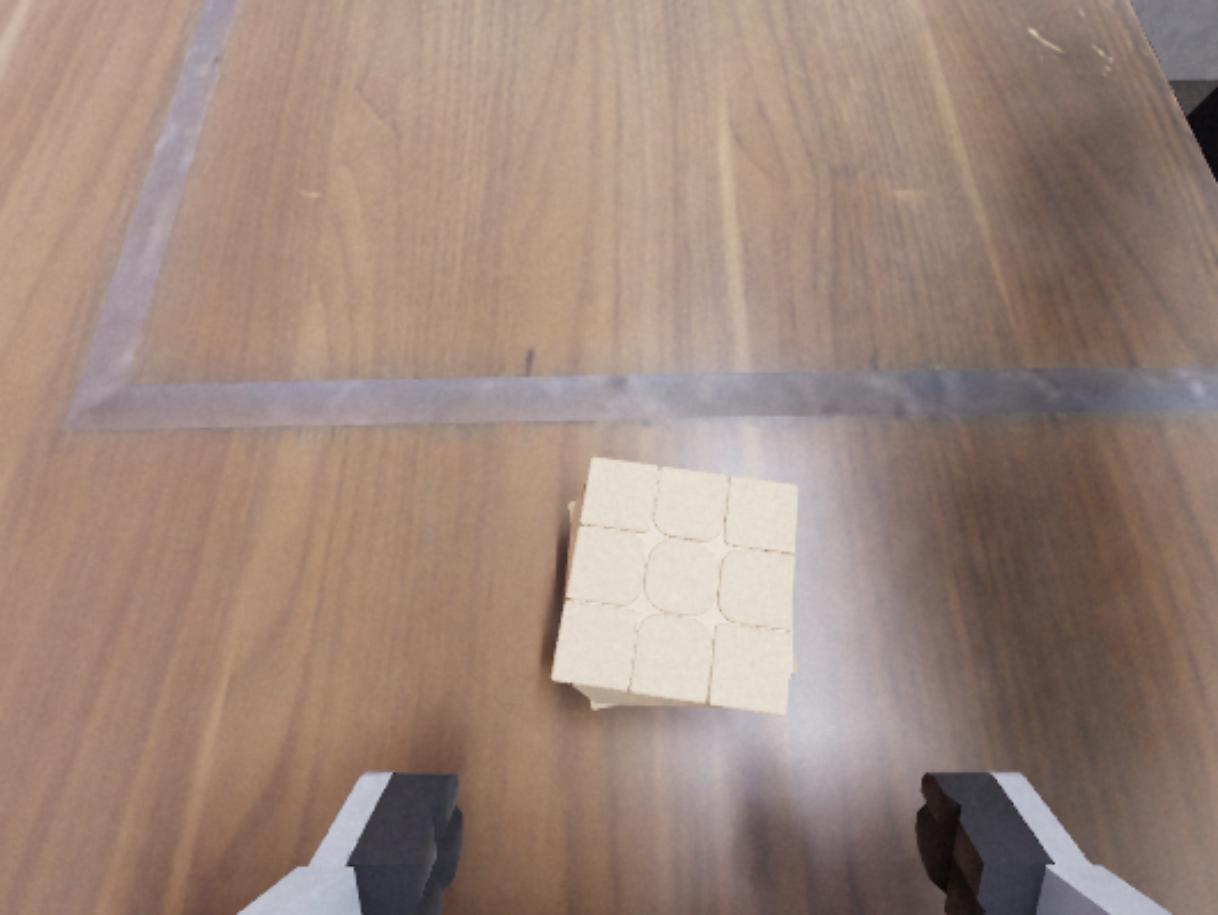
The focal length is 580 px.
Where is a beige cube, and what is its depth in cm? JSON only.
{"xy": [711, 628], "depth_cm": 13.8}
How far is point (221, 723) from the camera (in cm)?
17.8
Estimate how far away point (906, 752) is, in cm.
17.6
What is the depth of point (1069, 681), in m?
0.184
